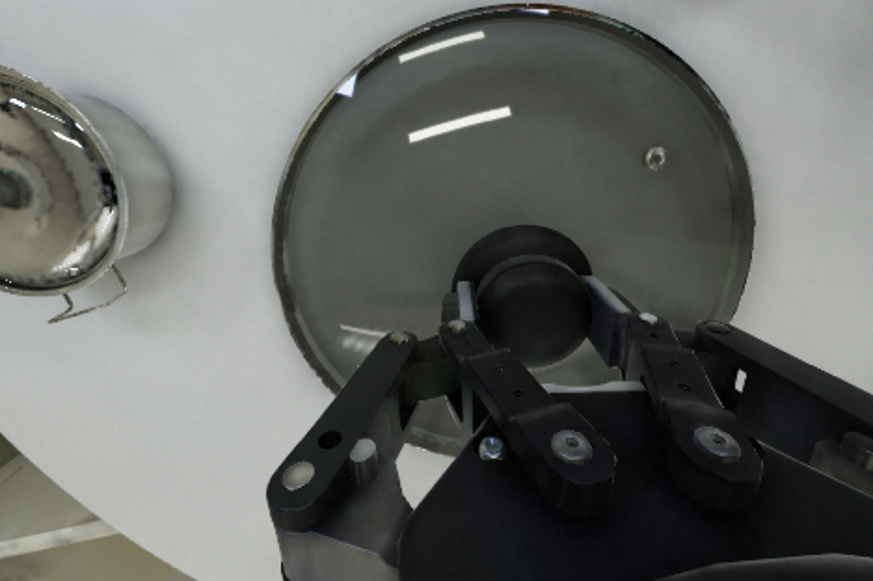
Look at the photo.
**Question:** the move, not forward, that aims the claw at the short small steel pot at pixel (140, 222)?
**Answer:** 183 mm left / 29 mm up.

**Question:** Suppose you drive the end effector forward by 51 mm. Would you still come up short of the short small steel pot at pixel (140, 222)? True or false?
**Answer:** False.

